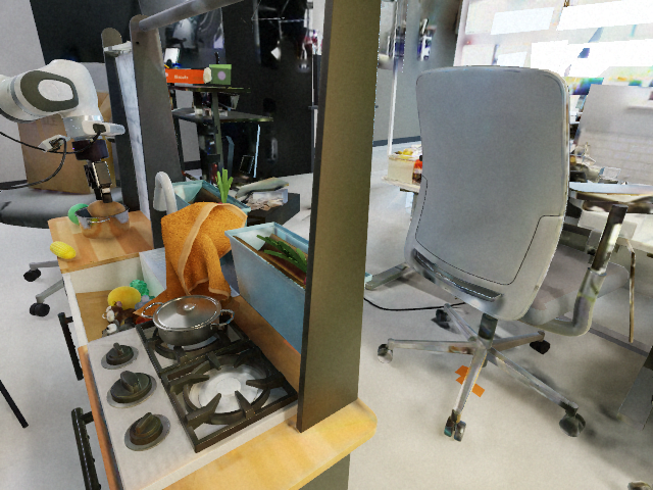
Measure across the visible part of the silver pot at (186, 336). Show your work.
True span: about 10.2 cm
Edge pixels: (162, 339), (230, 321)
Span in pixels = sqrt((230 - 162)^2 + (339 - 321)^2) = 70 px
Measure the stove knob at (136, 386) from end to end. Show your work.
True span: about 5.0 cm
Edge pixels: (112, 386), (152, 386)
Span in pixels = 152 - 112 = 40 px
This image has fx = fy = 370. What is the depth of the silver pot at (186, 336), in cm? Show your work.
Depth = focal length * true span / span in pixels = 370 * 10.2 / 70 = 53.9 cm
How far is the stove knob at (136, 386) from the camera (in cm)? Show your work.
Depth = focal length * true span / span in pixels = 370 * 5.0 / 40 = 46.2 cm
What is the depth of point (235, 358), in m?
0.55
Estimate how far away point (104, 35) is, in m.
1.02
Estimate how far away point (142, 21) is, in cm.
75.8
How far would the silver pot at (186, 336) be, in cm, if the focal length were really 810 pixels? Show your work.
Depth = focal length * true span / span in pixels = 810 * 10.2 / 70 = 118.0 cm
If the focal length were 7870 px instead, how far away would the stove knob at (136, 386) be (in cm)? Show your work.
Depth = focal length * true span / span in pixels = 7870 * 5.0 / 40 = 983.8 cm
